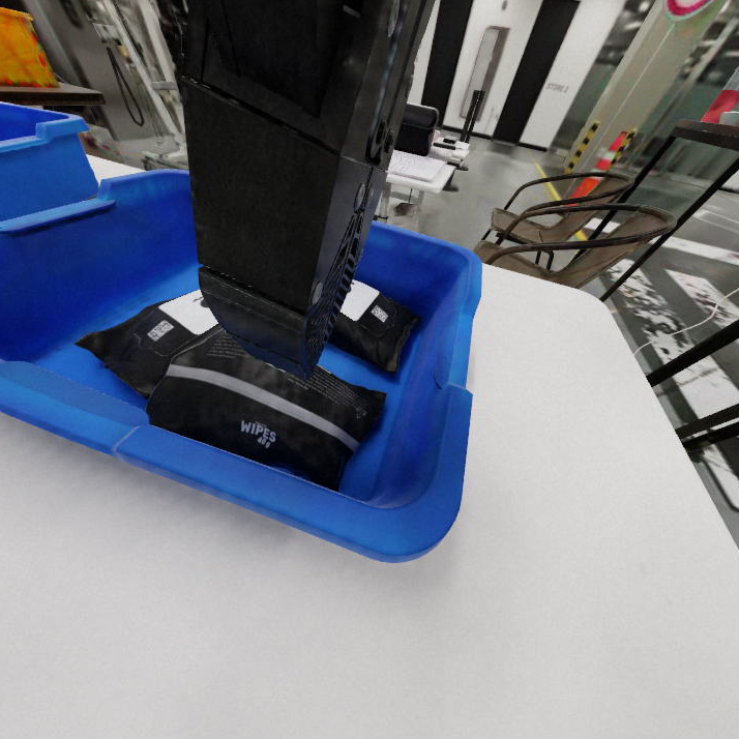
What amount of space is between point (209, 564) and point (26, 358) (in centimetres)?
20.5

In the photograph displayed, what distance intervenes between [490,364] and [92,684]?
30.5cm

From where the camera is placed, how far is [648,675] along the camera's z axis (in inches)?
4.40

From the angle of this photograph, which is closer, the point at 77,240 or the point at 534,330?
the point at 77,240

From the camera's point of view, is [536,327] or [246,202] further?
[536,327]

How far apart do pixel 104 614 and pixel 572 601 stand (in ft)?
0.768

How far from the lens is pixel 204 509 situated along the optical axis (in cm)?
13.5

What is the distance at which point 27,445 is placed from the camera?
14.6cm

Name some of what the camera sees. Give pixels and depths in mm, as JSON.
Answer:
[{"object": "black packet", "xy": [151, 349], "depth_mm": 167}, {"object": "chair", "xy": [498, 217], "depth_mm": 1612}]

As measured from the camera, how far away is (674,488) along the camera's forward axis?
179 mm

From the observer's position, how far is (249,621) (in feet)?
0.355

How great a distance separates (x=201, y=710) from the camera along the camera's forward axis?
3.58 inches

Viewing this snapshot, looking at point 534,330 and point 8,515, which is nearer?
point 8,515

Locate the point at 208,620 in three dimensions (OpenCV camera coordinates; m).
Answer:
(-0.074, 0.117, 0.107)

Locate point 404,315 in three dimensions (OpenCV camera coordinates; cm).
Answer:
(3.6, -5.3, 24.6)

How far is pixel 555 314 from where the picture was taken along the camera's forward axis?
31.8cm

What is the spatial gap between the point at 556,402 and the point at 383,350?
16.7 cm

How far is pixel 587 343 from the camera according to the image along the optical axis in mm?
285
